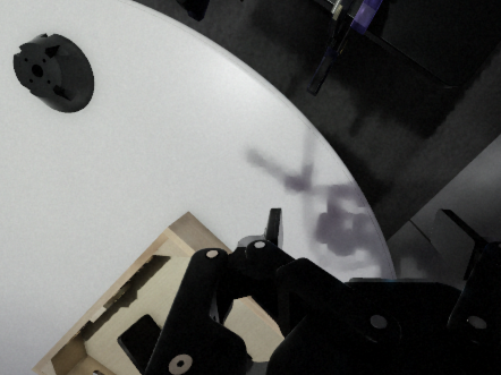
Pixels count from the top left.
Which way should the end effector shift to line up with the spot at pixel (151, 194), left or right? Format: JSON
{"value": "left"}
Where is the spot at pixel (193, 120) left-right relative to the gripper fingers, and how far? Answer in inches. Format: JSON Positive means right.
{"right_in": -5.7}
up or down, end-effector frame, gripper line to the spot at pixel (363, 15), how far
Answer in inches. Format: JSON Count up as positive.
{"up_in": 5.4}
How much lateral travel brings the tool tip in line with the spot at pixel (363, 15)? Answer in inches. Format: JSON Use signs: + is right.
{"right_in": 1.4}
